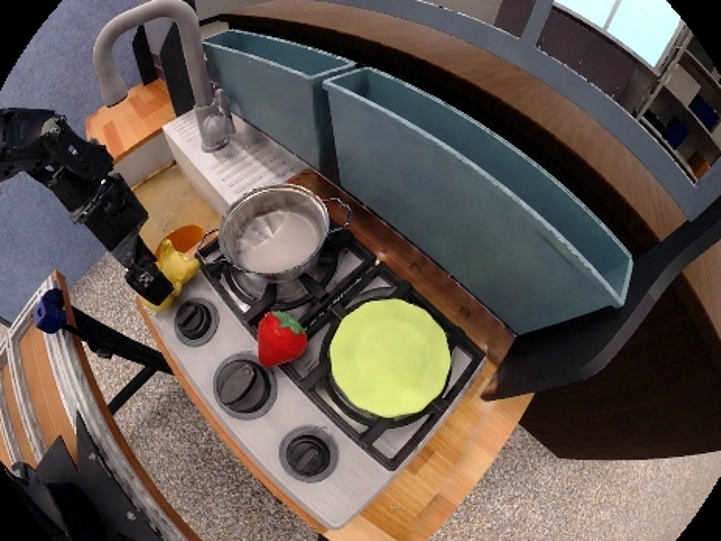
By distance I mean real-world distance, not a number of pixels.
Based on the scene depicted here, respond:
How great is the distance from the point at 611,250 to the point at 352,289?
213 mm

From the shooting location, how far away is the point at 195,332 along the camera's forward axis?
218 mm

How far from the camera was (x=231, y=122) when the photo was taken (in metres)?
0.324

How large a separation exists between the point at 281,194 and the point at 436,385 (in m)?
0.223

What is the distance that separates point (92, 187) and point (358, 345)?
0.803 ft

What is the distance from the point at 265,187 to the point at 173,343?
0.174 meters

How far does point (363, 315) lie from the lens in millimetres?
228

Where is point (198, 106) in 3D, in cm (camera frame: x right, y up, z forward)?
(-22.5, 22.8, 30.0)

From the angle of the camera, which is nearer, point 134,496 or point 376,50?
point 134,496

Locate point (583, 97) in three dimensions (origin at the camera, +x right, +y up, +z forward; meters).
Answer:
(0.121, 0.095, 0.098)

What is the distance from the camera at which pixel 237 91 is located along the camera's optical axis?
28.1 centimetres

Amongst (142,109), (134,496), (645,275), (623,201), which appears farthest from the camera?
(142,109)

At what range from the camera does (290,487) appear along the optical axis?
0.577 ft

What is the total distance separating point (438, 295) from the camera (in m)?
0.284

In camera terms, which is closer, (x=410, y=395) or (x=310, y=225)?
(x=410, y=395)

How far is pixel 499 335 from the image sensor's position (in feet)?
0.881

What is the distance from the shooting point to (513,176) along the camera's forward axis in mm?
166
